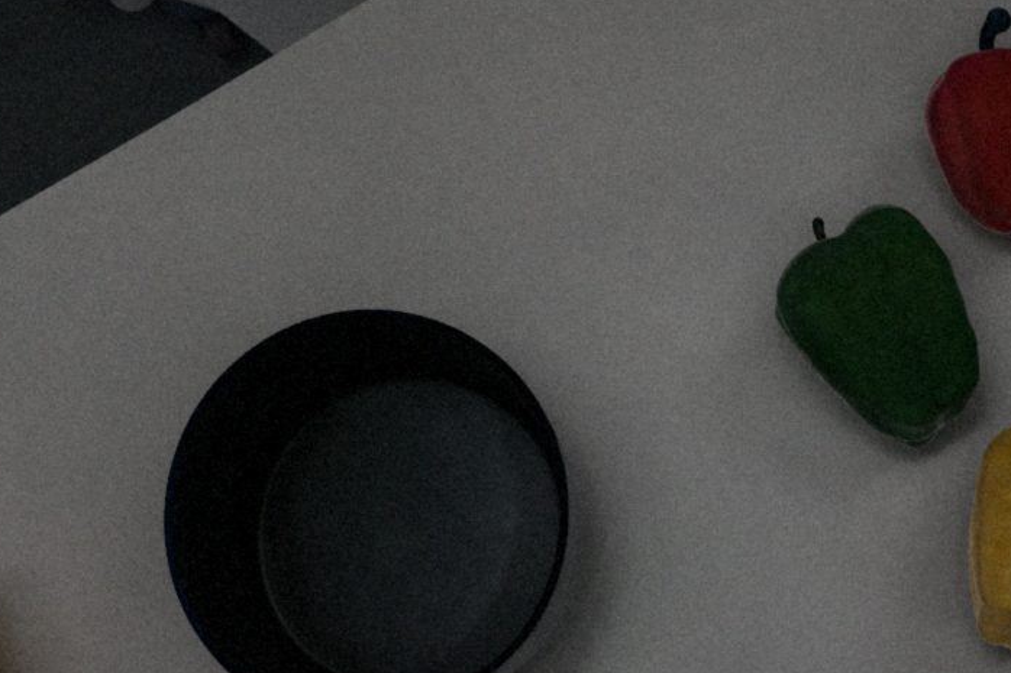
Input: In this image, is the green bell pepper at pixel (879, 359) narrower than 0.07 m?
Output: No
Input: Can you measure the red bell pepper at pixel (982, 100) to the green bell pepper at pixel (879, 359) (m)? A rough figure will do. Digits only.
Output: 0.12
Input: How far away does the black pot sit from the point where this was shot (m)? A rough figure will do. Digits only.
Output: 0.92
